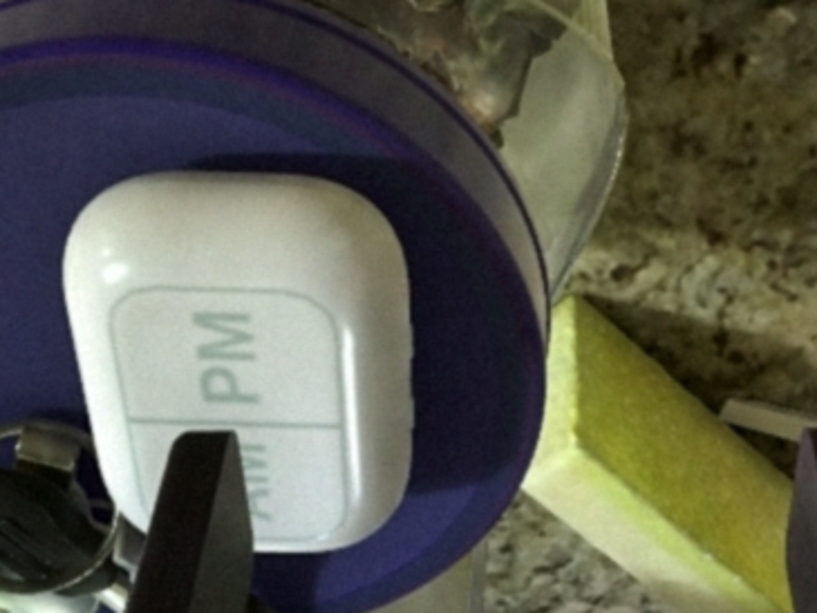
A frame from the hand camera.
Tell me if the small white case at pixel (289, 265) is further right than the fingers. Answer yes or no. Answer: No.
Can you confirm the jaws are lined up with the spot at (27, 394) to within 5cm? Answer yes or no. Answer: No.
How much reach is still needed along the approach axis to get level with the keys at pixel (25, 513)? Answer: 2.9cm or so.
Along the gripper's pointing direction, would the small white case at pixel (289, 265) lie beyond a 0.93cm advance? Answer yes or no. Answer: Yes.
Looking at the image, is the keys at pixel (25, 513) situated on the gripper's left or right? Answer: Going by the photo, left.
